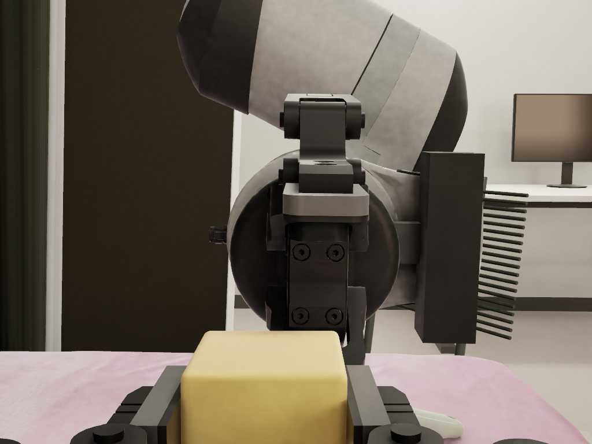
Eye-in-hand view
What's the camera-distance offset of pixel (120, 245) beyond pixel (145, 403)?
Pixel (120, 245) is 4.7 feet farther back.
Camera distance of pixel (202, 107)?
Its depth is about 5.5 feet.
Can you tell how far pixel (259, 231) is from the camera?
Looks like 1.0 feet.
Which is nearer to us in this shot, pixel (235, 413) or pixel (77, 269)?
Going with pixel (235, 413).
